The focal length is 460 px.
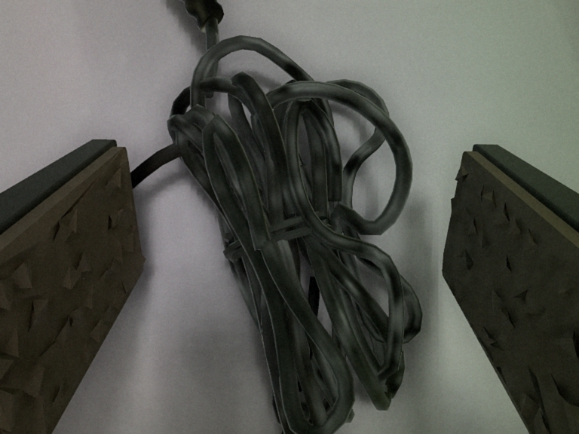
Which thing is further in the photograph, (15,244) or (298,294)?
(298,294)

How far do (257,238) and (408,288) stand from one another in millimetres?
35

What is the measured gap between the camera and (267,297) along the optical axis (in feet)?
0.262

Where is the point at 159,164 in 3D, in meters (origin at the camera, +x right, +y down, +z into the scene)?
(-0.025, -0.010, 0.087)

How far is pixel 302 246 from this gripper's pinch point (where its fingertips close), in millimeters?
13

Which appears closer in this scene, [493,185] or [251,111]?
[493,185]

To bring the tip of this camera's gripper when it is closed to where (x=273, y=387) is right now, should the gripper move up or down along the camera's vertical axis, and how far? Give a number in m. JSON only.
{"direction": "down", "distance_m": 0.032}

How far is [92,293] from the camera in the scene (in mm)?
63

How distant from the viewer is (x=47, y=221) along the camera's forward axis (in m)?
0.052

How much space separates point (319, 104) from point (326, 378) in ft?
0.179

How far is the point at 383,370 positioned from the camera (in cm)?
8.3

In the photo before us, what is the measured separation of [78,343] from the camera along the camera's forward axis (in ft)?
0.197

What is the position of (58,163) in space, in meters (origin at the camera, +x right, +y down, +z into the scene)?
(-0.033, -0.008, 0.066)

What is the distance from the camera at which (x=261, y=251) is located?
0.260 feet

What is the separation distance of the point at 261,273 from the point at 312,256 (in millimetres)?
11

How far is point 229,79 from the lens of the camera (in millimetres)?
88

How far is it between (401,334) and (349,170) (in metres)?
0.033

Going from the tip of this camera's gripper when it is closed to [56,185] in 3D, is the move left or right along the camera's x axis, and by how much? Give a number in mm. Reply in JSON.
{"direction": "left", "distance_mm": 31}

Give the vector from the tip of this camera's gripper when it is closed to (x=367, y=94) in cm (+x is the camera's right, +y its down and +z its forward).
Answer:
(1.6, -2.5, 1.3)

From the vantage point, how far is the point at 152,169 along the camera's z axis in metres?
0.087

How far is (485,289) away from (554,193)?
0.056ft

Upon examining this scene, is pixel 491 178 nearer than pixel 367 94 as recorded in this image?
Yes

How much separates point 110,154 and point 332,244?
4.1cm

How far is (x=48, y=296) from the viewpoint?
52mm

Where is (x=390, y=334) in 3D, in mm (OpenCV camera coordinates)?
(19, 22, 84)
